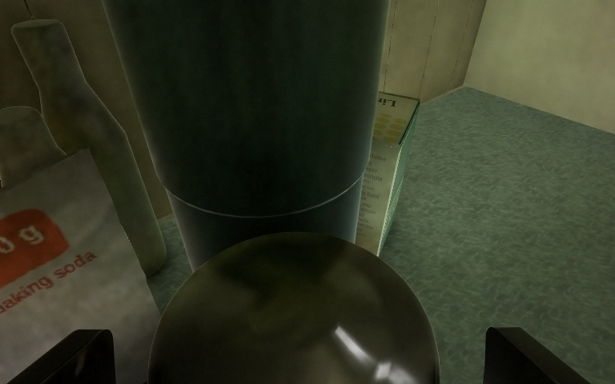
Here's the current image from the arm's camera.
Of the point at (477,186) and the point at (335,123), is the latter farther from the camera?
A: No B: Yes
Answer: A
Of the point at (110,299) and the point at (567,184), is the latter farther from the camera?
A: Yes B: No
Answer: A
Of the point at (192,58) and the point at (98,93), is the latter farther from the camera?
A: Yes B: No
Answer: A
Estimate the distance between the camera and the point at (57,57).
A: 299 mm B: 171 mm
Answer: B
